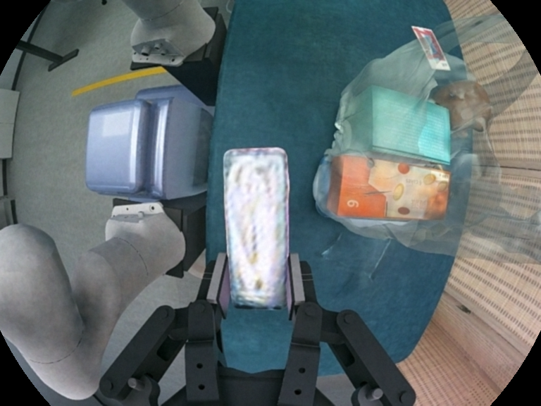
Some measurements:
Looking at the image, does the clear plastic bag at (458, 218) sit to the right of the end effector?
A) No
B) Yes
B
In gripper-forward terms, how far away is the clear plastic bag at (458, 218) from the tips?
0.3 in
